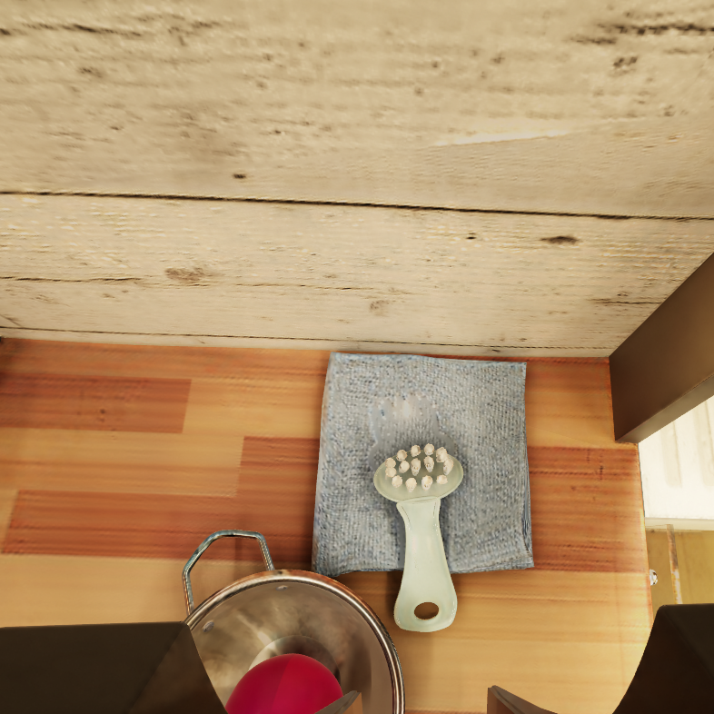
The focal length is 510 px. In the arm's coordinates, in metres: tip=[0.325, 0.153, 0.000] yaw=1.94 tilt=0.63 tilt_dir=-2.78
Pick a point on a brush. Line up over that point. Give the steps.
Brush: at (428, 580)
Spot straight below the gripper: (421, 644)
Offset right in the image ~ 0.004 m
Offset up in the image ~ 0.027 m
Image right, in the arm's axes = (cos(yaw), sin(yaw)) = (cos(1.94), sin(1.94)) = (-0.361, 0.933)
Image up, in the arm's axes = (-sin(yaw), cos(yaw)) = (-0.933, -0.361)
Move = offset right * image right + offset up * image up = 0.004 * (-0.361, 0.933) + 0.027 * (-0.933, -0.361) = (-0.027, -0.006) m
New position = tip + move = (0.325, 0.153) + (-0.027, -0.006) = (0.298, 0.147) m
Length of the move = sqrt((-0.027)**2 + (-0.006)**2) = 0.028 m
Lined up before the move (within 0.02 m)? 0.028 >= 0.02, so no
